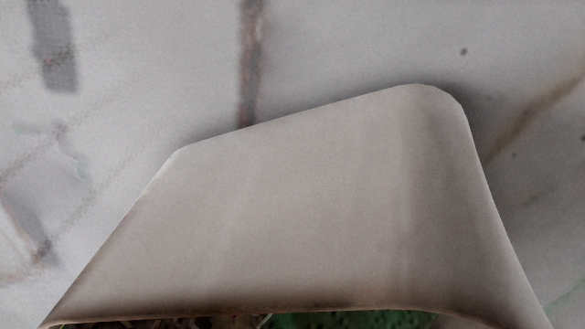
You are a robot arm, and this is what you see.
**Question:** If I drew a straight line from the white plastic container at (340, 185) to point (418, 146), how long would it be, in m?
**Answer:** 0.022 m

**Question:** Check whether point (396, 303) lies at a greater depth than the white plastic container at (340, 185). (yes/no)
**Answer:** no

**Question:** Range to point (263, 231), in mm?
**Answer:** 102 mm

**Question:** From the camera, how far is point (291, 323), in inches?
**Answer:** 5.1 in

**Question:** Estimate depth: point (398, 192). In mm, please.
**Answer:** 98 mm

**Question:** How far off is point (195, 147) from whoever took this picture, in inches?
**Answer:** 6.2 in

